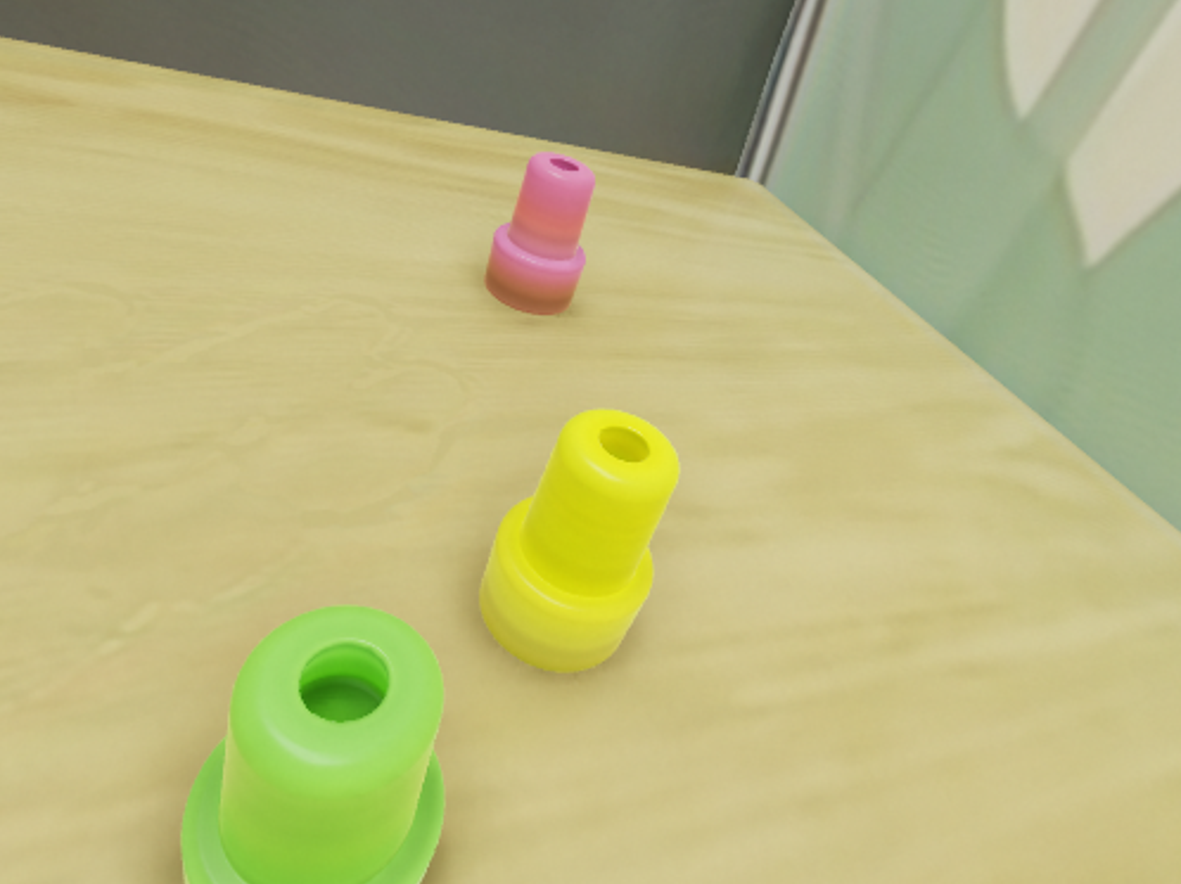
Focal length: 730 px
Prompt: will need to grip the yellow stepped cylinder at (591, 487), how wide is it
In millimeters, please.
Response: 25 millimetres

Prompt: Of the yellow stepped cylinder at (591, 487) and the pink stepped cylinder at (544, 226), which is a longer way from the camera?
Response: the pink stepped cylinder

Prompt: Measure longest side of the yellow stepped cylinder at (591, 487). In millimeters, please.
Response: 42 millimetres

